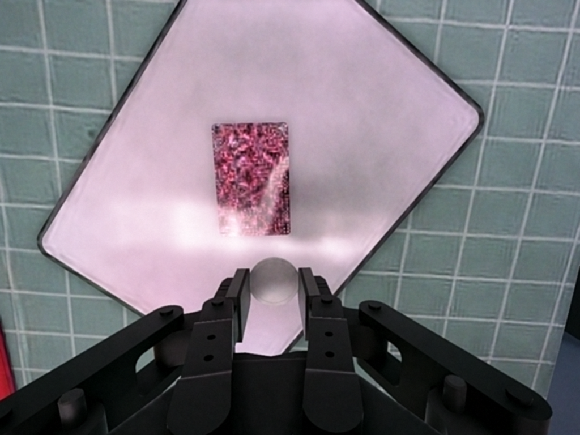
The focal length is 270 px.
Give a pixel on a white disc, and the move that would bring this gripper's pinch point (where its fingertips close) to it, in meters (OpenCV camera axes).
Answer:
(275, 288), offset (0.000, 0.001, 0.005)

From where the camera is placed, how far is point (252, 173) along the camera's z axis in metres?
0.210

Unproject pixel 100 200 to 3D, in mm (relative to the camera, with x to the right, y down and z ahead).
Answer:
(-150, -14, 216)

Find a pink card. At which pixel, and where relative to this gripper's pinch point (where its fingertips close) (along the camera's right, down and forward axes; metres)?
[259,190], offset (-0.015, -0.060, 0.063)

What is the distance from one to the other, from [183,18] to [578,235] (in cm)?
35.5

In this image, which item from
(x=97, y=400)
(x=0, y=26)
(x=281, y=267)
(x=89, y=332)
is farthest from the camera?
(x=89, y=332)

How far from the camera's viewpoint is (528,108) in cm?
20.9

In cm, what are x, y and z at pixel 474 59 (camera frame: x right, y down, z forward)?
(13.6, -11.7, 20.2)

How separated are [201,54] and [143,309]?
0.209 meters

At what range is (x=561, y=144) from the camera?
215 mm

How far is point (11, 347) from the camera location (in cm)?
24.7

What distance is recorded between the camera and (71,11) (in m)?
0.194

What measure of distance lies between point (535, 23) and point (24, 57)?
37.1 centimetres

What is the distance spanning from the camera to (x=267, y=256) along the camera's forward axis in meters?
0.227

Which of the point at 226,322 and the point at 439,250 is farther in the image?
the point at 439,250

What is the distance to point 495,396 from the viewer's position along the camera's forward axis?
0.216 ft

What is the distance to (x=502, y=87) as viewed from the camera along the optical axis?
0.206 metres

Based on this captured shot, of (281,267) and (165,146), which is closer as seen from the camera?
(281,267)

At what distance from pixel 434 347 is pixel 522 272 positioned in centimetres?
21.9
